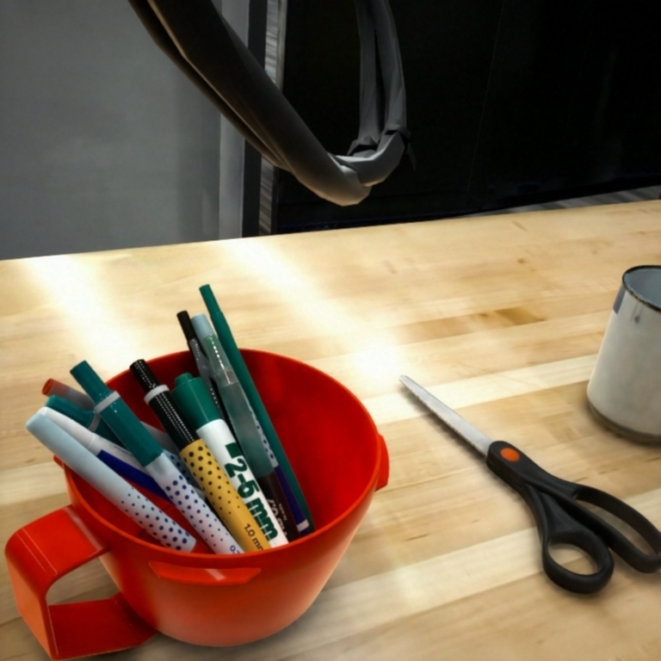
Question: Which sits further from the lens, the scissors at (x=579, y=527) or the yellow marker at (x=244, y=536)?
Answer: The scissors

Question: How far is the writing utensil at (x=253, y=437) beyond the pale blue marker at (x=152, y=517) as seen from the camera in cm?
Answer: 4.8 centimeters

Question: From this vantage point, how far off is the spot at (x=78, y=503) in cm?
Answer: 28.0 centimeters

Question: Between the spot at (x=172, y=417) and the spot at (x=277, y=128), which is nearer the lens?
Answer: The spot at (x=277, y=128)

